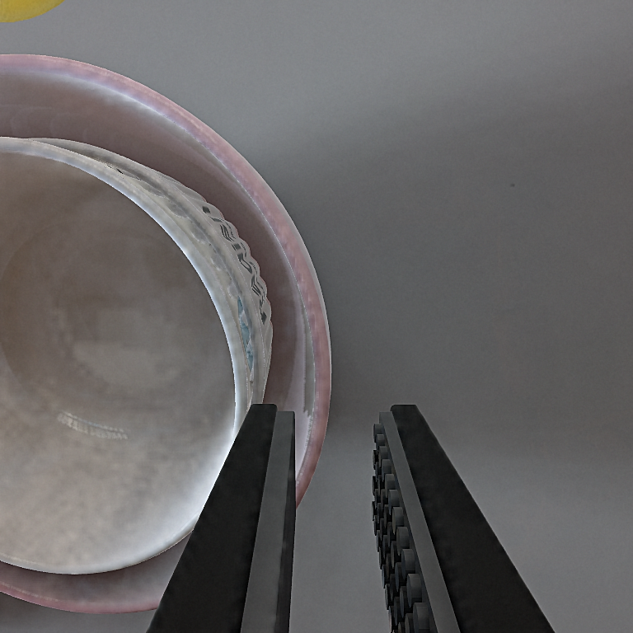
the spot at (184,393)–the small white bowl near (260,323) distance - 6 centimetres
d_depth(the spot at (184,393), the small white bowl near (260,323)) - 5 centimetres
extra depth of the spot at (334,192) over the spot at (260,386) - 6 centimetres
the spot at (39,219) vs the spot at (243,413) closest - The spot at (243,413)
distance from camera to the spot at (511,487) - 22 centimetres
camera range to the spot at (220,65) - 20 centimetres
